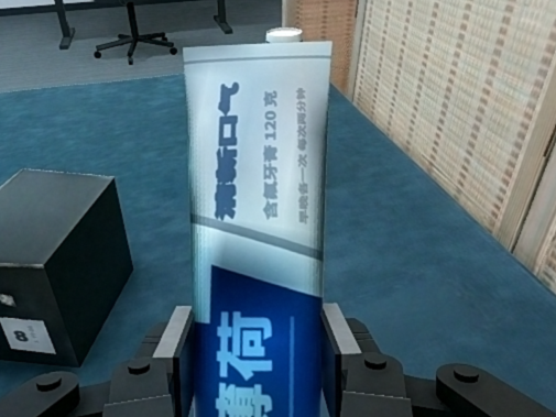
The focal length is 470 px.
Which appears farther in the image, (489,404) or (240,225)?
(240,225)

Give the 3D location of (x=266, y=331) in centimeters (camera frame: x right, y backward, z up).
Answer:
(-0.3, -13.3, -3.4)

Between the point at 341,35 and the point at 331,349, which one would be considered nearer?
the point at 331,349

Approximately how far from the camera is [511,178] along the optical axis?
458mm

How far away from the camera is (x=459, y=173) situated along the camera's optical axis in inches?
21.42

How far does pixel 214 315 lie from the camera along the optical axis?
0.14 m

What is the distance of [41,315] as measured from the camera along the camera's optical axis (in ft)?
1.00

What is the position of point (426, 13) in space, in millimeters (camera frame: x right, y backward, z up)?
(184, -577, 243)

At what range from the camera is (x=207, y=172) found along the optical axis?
0.15 metres

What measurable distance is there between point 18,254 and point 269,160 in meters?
0.22

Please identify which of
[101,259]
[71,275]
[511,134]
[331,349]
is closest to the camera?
[331,349]

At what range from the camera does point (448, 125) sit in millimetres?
555

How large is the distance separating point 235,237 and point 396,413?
0.07m

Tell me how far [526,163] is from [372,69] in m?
0.37

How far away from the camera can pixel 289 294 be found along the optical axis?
0.447 ft

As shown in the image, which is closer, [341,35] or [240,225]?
[240,225]

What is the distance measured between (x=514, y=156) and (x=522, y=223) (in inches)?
2.53

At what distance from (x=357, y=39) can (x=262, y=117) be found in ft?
2.31

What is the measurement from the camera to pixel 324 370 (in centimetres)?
13.7

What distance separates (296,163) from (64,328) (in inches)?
9.48

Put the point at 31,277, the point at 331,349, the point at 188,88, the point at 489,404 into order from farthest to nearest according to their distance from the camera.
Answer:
the point at 31,277
the point at 188,88
the point at 331,349
the point at 489,404

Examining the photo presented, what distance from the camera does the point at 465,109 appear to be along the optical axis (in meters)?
0.52

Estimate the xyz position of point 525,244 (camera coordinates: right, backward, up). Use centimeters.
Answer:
(23.0, -45.0, -3.3)
